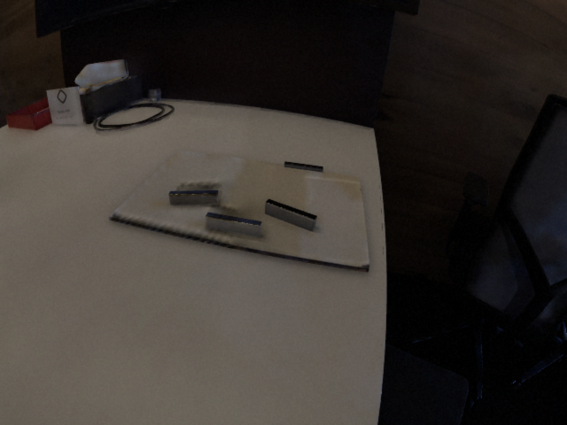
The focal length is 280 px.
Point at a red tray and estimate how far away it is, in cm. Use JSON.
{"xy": [27, 119], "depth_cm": 53.3}
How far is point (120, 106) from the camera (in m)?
0.660
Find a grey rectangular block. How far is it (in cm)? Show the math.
Location: (302, 217)
Edges: (265, 205), (315, 224)
Span in the image = sqrt((315 - 265)^2 + (224 - 205)^2) = 53 px
Real span: about 6.0 cm
Distance = focal length * real span / span in the image = 280 * 6.0 / 53 = 31.7 cm
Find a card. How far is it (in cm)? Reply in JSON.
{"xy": [59, 102], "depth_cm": 54.0}
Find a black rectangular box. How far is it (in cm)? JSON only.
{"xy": [96, 108], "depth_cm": 57.3}
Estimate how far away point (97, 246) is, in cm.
25.6
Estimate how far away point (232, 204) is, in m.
0.329
